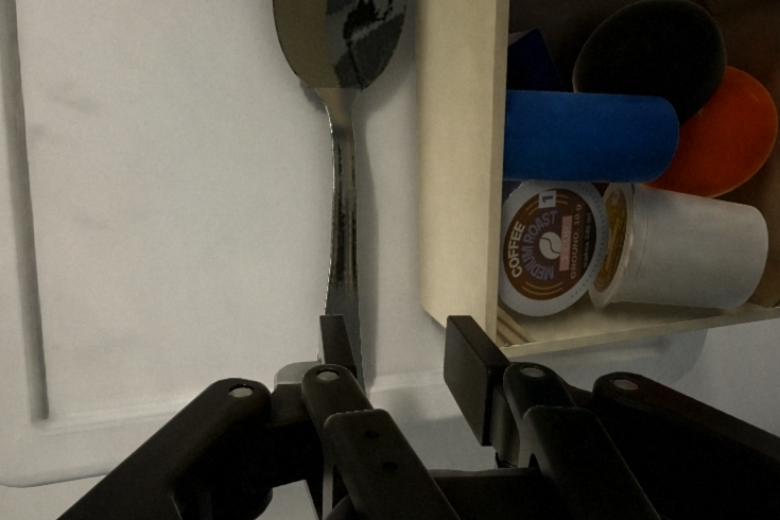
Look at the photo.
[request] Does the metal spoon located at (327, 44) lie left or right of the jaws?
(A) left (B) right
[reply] (A)
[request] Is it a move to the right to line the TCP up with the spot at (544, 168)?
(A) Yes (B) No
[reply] (A)
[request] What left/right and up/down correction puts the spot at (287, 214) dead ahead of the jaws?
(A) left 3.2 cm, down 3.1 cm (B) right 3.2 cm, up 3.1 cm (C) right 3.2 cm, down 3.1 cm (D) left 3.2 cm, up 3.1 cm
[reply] (D)
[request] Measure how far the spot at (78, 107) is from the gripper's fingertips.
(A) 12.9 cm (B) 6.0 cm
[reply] (A)
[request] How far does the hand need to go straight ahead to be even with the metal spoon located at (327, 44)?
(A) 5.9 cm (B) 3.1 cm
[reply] (A)
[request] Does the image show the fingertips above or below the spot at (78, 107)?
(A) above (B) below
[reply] (B)
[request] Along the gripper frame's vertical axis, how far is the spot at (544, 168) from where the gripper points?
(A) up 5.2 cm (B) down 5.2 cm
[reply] (A)
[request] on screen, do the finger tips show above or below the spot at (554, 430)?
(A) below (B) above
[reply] (B)
